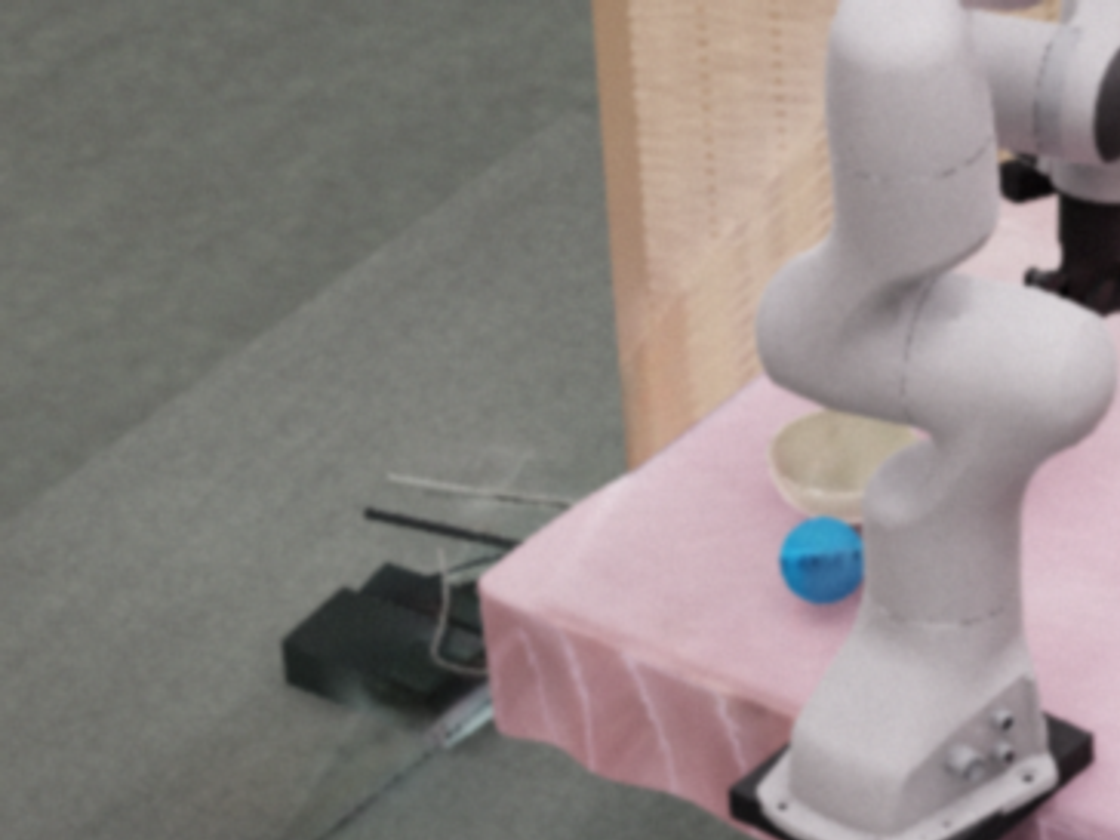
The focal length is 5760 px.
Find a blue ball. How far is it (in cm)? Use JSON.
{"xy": [832, 558], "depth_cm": 425.2}
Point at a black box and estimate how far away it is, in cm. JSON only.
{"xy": [401, 669], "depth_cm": 540.0}
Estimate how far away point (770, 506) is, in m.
4.399
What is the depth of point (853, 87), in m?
3.719
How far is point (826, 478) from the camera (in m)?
4.405
